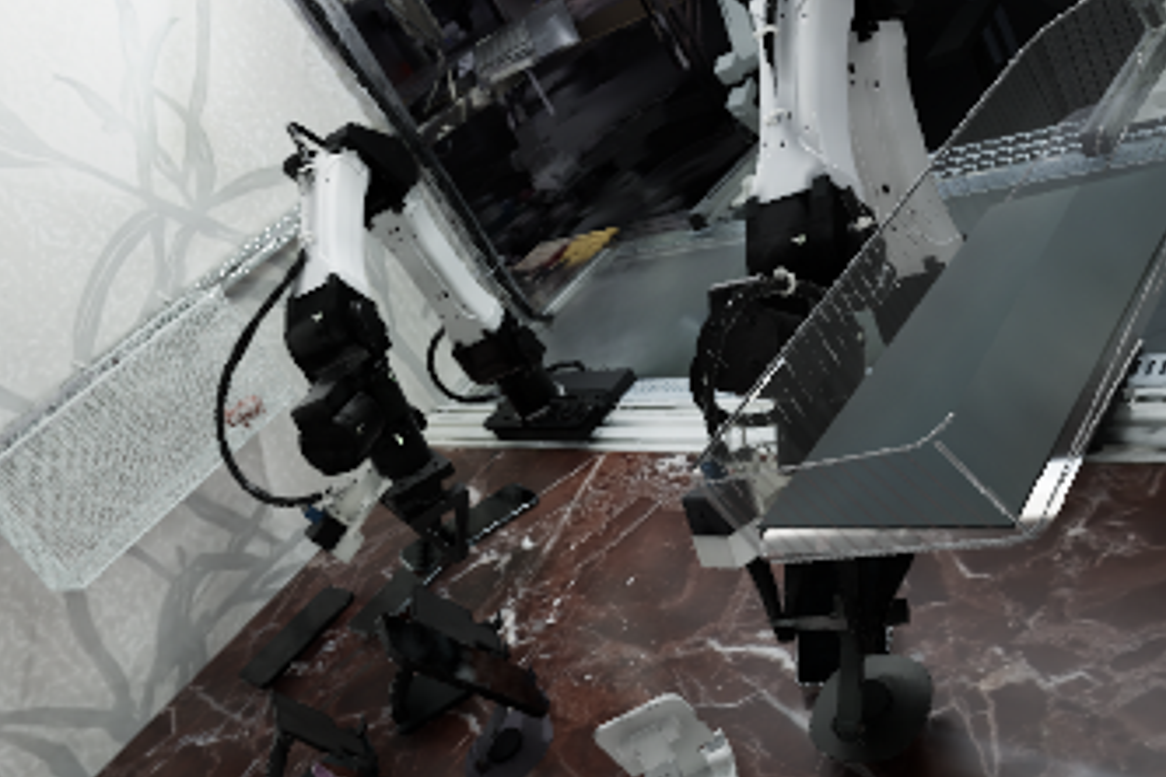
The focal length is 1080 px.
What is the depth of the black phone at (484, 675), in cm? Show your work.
Physical size: about 15.2 cm
Endpoints: (378, 632), (546, 701)
Size in pixels = sqrt((546 - 378)^2 + (701 - 632)^2) = 182 px
Depth = focal length * physical size / size in pixels = 1080 * 15.2 / 182 = 90.2 cm
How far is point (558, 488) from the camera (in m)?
1.24
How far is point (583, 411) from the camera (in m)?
1.31
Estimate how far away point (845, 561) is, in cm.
64.6
